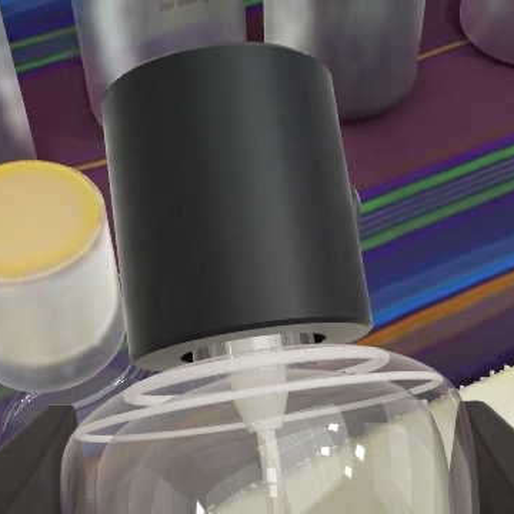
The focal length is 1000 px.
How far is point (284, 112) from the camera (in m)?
0.11
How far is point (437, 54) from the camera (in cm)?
36.1
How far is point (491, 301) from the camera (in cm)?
28.8
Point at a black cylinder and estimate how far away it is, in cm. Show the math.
Position in the image: (246, 114)
Opposite edges: (207, 44), (250, 336)
Apparent span = √((250 - 207)² + (336 - 44)²) = 295 px
Actual span ≈ 3.2 cm
Depth = focal length · actual span / apparent span = 1000 · 3.2 / 295 = 10.8 cm
